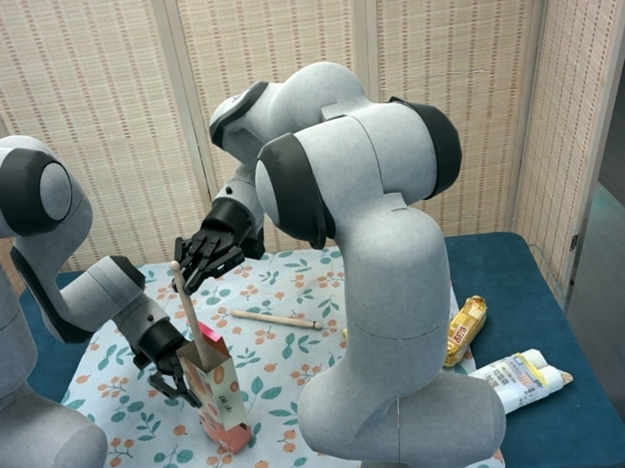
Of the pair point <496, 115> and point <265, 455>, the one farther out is point <496, 115>.
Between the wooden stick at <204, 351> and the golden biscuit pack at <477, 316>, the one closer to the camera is the wooden stick.
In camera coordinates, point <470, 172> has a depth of 5.7 ft.
